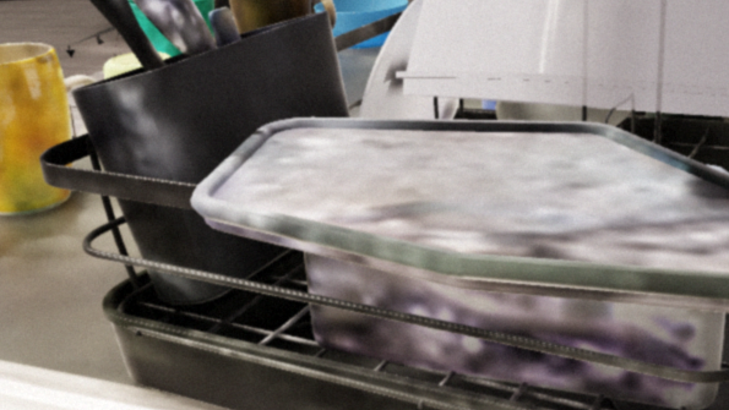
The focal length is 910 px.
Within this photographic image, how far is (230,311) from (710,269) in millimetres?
309

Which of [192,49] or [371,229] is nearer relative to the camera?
[371,229]

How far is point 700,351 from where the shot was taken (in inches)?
12.49

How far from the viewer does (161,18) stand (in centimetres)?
45.5

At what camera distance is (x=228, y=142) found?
1.428 ft

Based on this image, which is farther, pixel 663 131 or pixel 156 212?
pixel 663 131

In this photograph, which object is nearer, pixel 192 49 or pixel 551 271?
pixel 551 271

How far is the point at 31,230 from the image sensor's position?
2.131ft

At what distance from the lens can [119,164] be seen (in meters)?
0.42

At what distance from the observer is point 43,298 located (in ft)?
1.80

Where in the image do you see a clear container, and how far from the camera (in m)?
[526,224], 0.267 m

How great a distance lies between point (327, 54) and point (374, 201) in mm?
227

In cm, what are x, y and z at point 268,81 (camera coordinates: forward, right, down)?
(46.2, -4.8, -6.3)

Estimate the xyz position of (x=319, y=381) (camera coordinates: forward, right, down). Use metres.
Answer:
(0.369, -0.018, 0.072)

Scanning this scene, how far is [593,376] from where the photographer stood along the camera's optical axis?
0.34m

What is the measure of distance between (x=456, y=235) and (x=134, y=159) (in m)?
0.20

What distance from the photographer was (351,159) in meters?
0.34

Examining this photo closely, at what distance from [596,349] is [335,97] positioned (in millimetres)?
233
